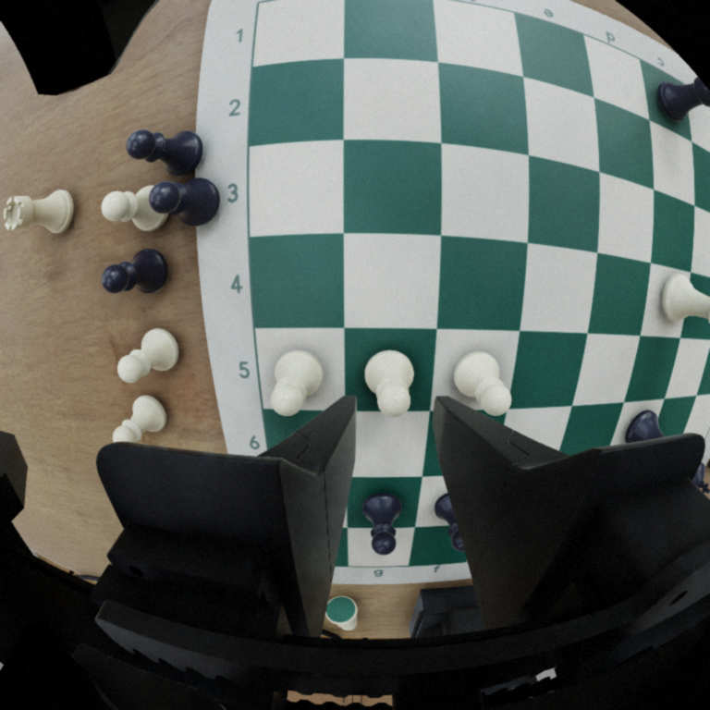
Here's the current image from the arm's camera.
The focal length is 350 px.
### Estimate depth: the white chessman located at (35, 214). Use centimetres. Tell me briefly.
Maybe 10.4cm.

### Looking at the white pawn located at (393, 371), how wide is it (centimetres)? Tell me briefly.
Roughly 1.9cm.

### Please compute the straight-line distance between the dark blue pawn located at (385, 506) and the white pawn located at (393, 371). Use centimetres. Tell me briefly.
It's about 7.5cm.

